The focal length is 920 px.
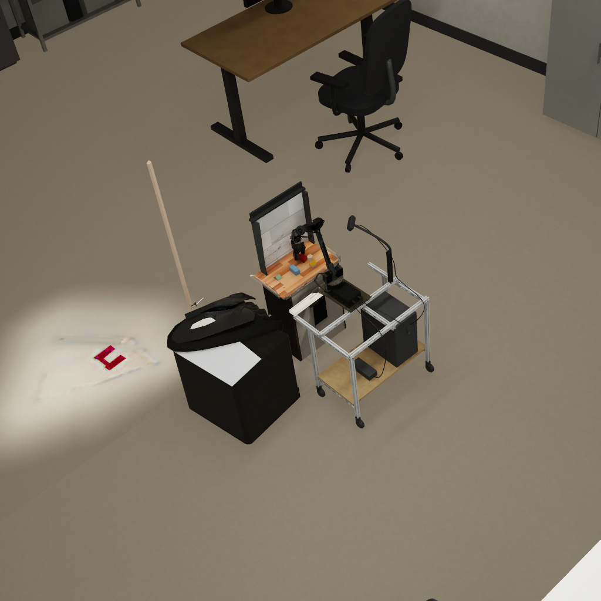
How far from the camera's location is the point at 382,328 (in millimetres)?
4477

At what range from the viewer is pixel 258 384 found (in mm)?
4576

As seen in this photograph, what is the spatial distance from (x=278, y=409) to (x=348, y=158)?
2.145 m

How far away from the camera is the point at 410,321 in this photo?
4.649m

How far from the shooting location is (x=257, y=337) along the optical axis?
181.88 inches

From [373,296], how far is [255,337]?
2.068ft

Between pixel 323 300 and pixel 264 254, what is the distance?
0.410m

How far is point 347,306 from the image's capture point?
457.9 cm

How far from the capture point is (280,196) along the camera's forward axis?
184.98 inches

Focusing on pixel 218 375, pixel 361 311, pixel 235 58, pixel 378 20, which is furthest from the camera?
pixel 235 58

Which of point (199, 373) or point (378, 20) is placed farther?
point (378, 20)

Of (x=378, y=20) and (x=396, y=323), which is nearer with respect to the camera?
(x=396, y=323)

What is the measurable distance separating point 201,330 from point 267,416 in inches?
22.50

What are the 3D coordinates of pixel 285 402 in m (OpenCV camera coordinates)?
(-0.079, 0.536, 4.851)

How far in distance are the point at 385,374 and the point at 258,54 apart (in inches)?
99.99

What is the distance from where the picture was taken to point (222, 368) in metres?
4.495

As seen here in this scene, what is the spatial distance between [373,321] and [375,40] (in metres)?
1.907

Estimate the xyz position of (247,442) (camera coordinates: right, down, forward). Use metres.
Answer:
(-0.271, 0.734, 4.751)

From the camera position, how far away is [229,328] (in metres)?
4.609

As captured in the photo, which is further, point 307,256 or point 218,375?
point 307,256

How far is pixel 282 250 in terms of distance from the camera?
4.928 metres

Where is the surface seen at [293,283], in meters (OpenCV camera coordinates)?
(-0.038, -0.090, 4.798)

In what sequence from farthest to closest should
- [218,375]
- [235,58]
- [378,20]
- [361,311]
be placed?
1. [235,58]
2. [378,20]
3. [361,311]
4. [218,375]
